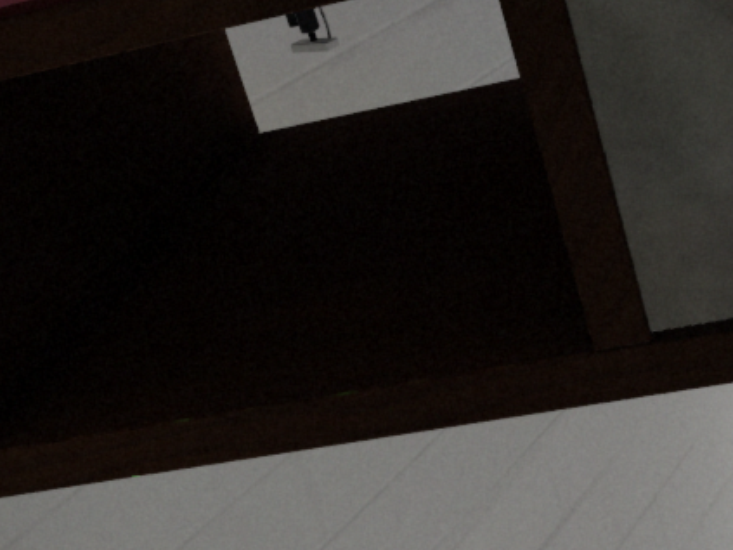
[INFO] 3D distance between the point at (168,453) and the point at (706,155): 9.1 cm
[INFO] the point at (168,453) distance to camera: 23.7 cm
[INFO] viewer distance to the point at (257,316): 26.4 cm
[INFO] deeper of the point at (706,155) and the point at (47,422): the point at (47,422)
